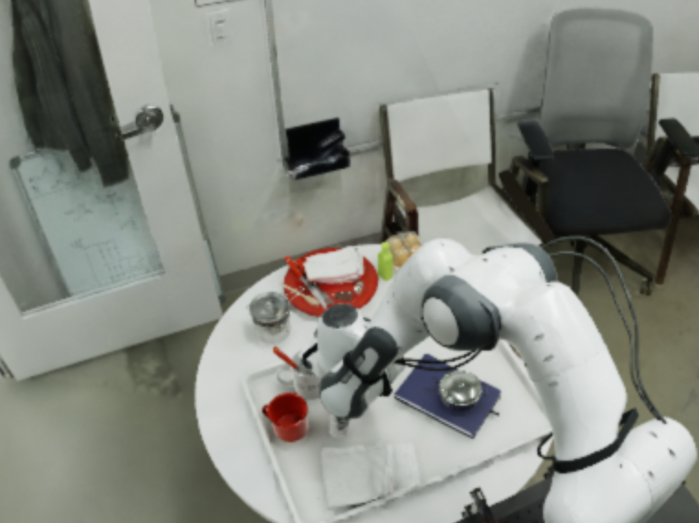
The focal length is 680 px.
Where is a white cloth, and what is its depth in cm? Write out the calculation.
Pixel: (347, 485)
Edges: (324, 479), (417, 467)
Span in pixels = √((417 - 324)² + (479 - 467)²) = 94 px
True span ≈ 20.8 cm
Distance from the camera = focal length × true span / span in pixels = 680 × 20.8 / 94 = 150.5 cm
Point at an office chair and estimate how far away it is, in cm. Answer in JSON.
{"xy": [593, 74], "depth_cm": 252.2}
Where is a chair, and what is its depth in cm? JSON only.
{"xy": [481, 217], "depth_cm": 260.6}
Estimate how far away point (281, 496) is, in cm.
141.0
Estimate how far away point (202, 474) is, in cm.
220.9
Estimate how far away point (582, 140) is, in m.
2.75
